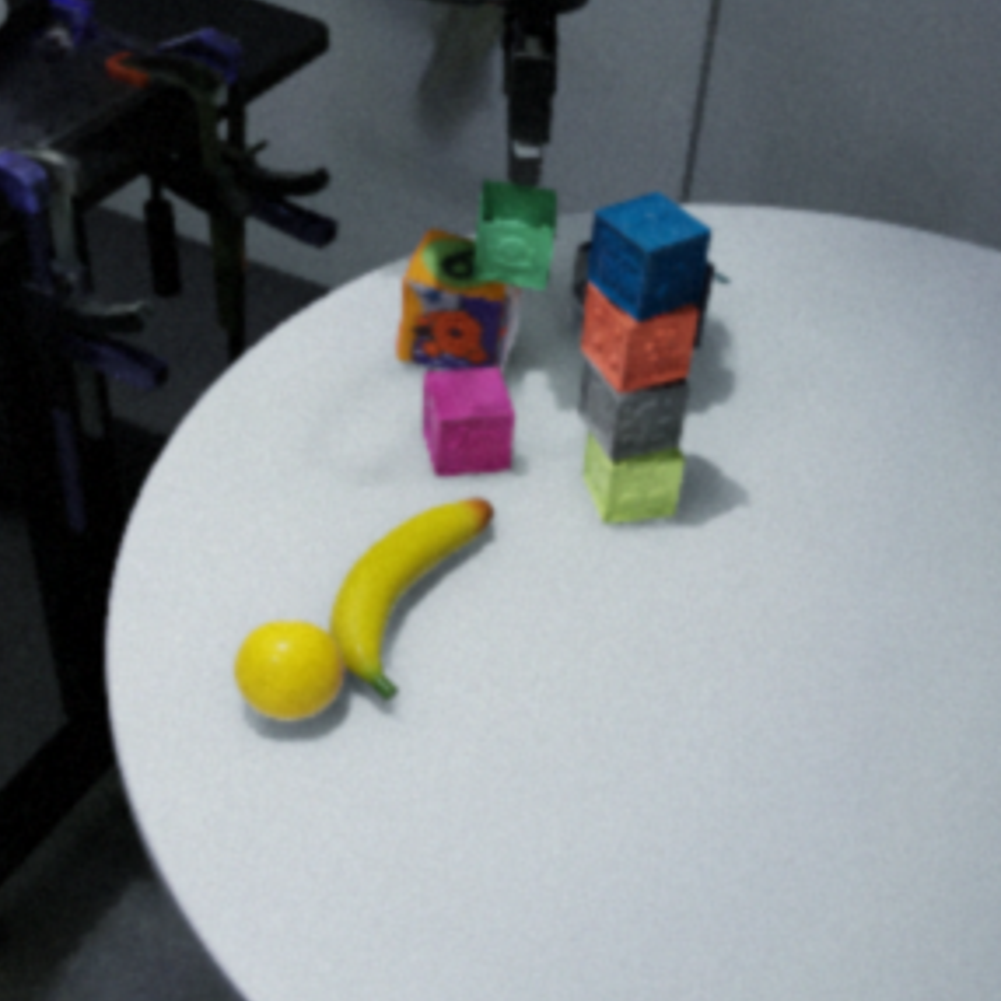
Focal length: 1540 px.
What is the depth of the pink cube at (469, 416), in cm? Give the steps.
Real span ≈ 7.7 cm
Opposite edges: (469, 367), (469, 476)
Span in the image = 476 - 367 = 109 px
Depth = focal length * real span / span in the image = 1540 * 7.7 / 109 = 108.8 cm
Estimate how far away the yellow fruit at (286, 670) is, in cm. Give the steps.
Real span ≈ 5.9 cm
Opposite edges: (235, 670), (342, 670)
Span in the image = 342 - 235 = 107 px
Depth = focal length * real span / span in the image = 1540 * 5.9 / 107 = 84.9 cm
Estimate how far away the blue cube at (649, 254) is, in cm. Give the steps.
Real span ≈ 8.2 cm
Opposite edges: (649, 192), (649, 317)
Span in the image = 317 - 192 = 125 px
Depth = focal length * real span / span in the image = 1540 * 8.2 / 125 = 101.0 cm
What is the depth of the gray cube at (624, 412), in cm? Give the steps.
Real span ≈ 7.4 cm
Opposite edges: (578, 403), (682, 424)
Span in the image = sqrt((682 - 578)^2 + (424 - 403)^2) = 106 px
Depth = focal length * real span / span in the image = 1540 * 7.4 / 106 = 107.5 cm
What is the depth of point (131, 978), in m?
1.568
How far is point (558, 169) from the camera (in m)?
2.183
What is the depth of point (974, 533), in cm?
113.3
